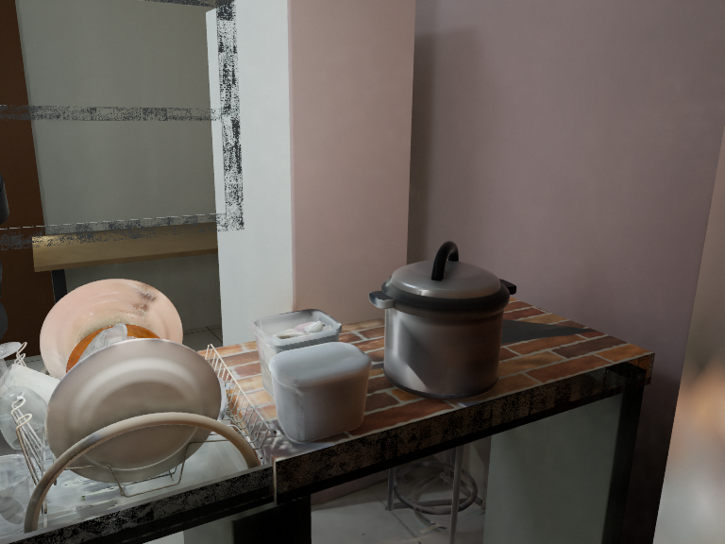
A straight line from the cooking pot near (452, 318) to the white plastic storage tub near (337, 403) would be 0.27 metres long.
A straight line from the spot at (313, 342) to the wire dish rack near (41, 498) would be 0.49 metres long.
A straight line from the spot at (309, 506) to the spot at (575, 411) would be 0.82 metres long.
A straight line from the spot at (535, 462) to the spot at (272, 72) would be 1.42 metres long.
